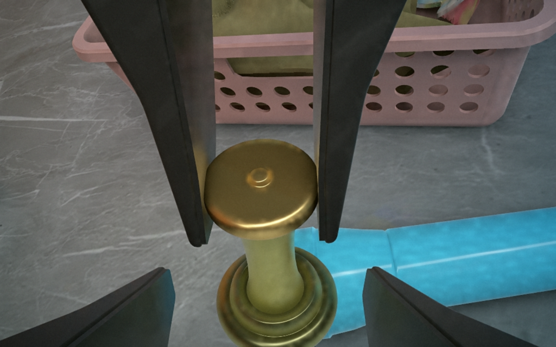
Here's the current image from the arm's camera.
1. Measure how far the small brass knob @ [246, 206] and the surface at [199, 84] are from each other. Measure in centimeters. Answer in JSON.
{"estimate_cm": 2.5}
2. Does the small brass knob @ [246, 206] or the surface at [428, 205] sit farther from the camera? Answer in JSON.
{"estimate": "surface at [428, 205]"}
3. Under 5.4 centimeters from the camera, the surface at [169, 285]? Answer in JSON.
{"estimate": false}
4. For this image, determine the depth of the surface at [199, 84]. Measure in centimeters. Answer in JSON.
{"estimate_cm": 10.0}
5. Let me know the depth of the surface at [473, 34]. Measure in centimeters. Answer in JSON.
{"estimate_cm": 23.4}
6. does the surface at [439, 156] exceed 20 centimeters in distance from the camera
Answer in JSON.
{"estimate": true}
